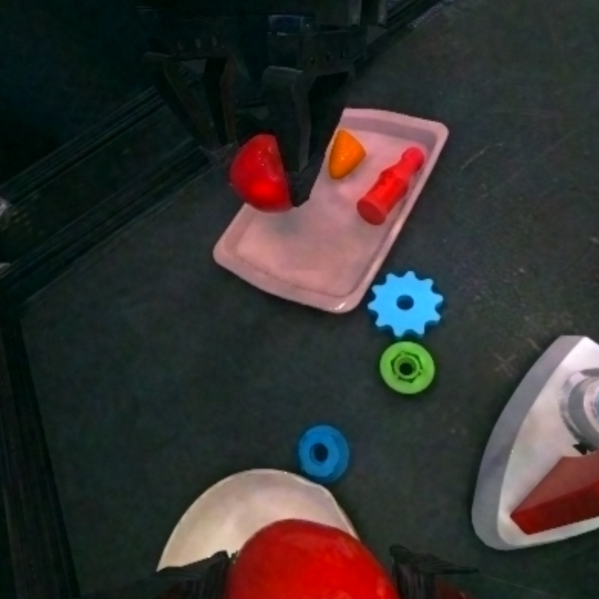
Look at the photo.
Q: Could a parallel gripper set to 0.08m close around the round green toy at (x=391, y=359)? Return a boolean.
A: True
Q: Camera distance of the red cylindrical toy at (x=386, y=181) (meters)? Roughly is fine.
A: 0.24m.
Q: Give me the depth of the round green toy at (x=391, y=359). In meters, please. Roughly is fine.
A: 0.20m.
